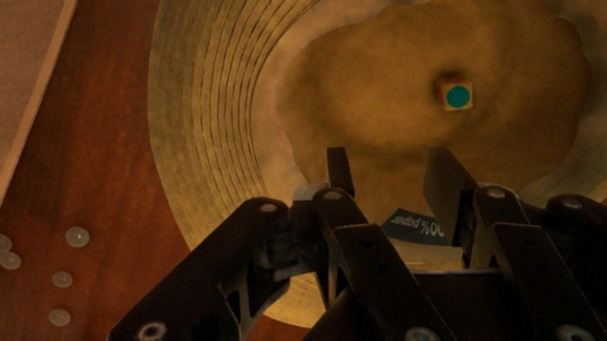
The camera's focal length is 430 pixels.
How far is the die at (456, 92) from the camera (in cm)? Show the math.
True size ≈ 2.4 cm
Endpoints: (438, 95), (471, 90)
Size in the image = √((471 − 438)² + (95 − 90)²) = 33 px
Depth = focal length × true size / size in the image = 430 × 2.4 / 33 = 31.3 cm
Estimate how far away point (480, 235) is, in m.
0.11
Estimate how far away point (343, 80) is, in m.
0.32
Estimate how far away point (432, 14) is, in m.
0.30
